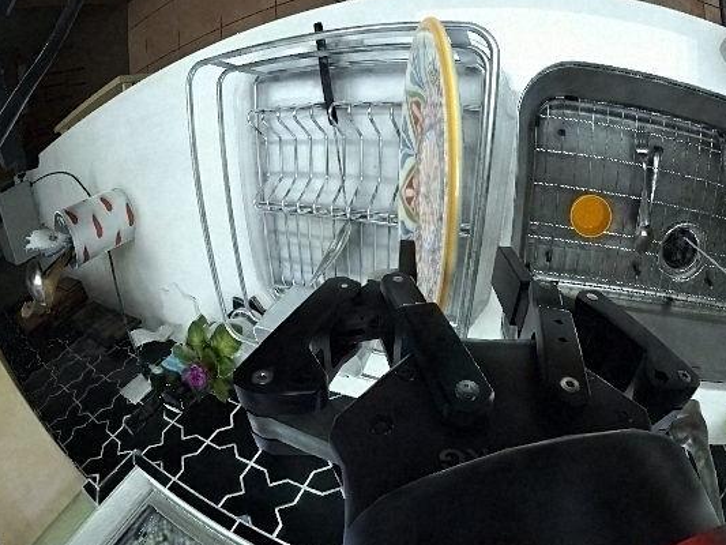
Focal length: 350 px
**nearer the camera? the orange bowl at x=583, y=211 or the silver dish rack at x=213, y=267
1) the silver dish rack
2) the orange bowl**
1

**How far does the spot at x=96, y=356 lie from the point of view of this shot?
1) 44 cm
2) 79 cm
3) 24 cm**
2

**Estimate the distance that separates the silver dish rack at x=213, y=267 and the metal utensil at x=341, y=241.
1) 10 cm
2) 18 cm**
2

**Which of the spot at x=386, y=53 or the plate at x=433, y=134 is the shorter distance from the camera?
1) the plate at x=433, y=134
2) the spot at x=386, y=53**
1

**how much deeper in the frame is the spot at x=91, y=384 than the metal utensil at x=341, y=241
1) 112 cm
2) 28 cm
3) 56 cm**
2

**How much distance separates the camera from the spot at x=108, y=162?
1) 37 cm
2) 67 cm
3) 122 cm**
2

**If I'm looking through this camera, how far away is the spot at x=149, y=200?
1) 39 cm
2) 65 cm**
2

**Which of the spot at x=206, y=324 or the spot at x=560, y=323 is the shorter distance from the camera?
1) the spot at x=206, y=324
2) the spot at x=560, y=323**
2

